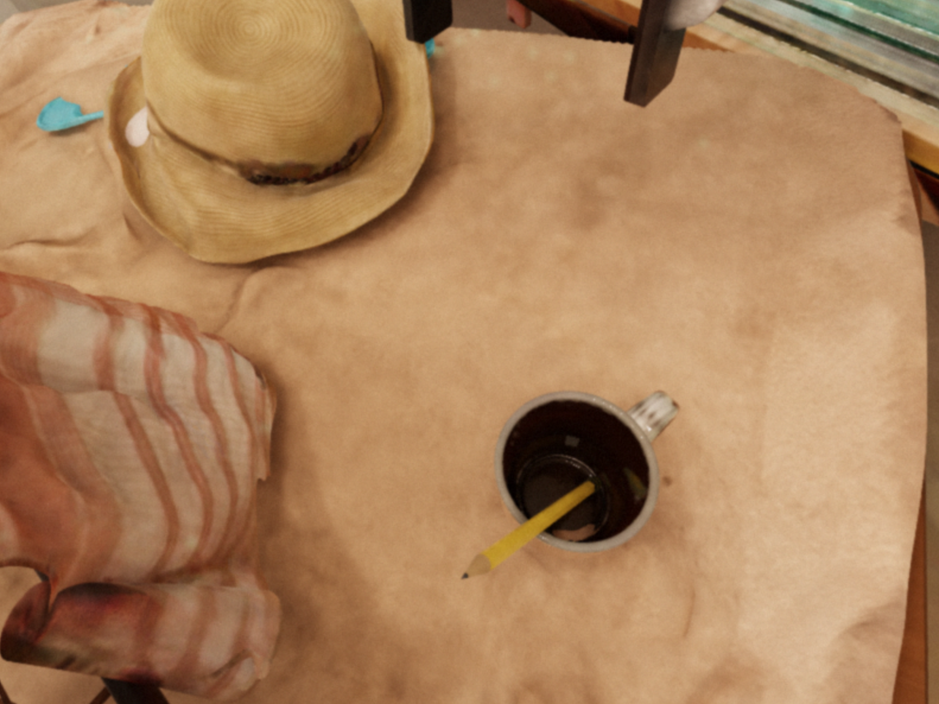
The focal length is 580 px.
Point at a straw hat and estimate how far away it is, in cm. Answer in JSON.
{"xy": [224, 165], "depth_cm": 48.5}
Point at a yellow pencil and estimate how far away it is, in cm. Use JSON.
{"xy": [487, 563], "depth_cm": 21.1}
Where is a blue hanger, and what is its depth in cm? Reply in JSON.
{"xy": [68, 116], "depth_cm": 60.2}
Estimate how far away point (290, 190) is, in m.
0.498
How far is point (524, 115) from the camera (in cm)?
50.6
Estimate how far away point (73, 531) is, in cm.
17.4
